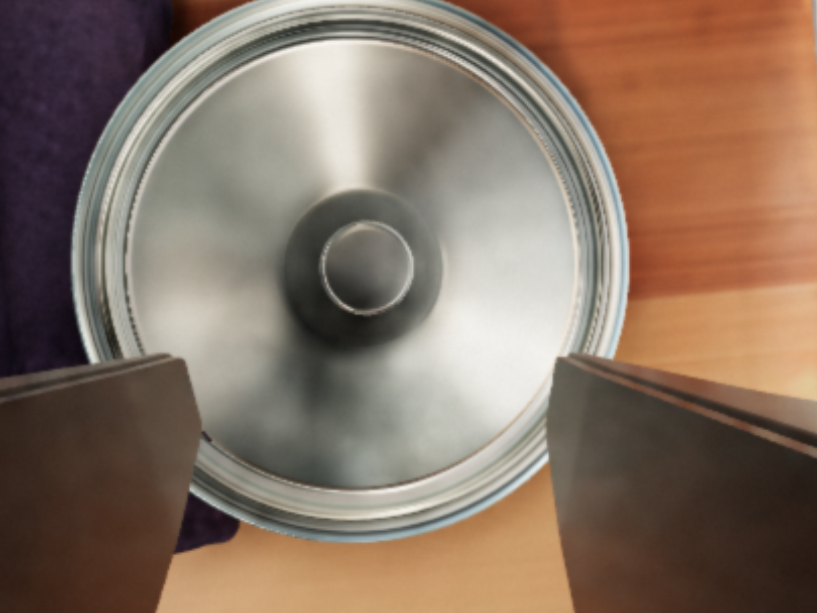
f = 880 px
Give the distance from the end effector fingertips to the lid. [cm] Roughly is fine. Around 6 cm.
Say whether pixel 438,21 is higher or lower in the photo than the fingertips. Higher.
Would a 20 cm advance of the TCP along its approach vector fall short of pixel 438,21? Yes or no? No.
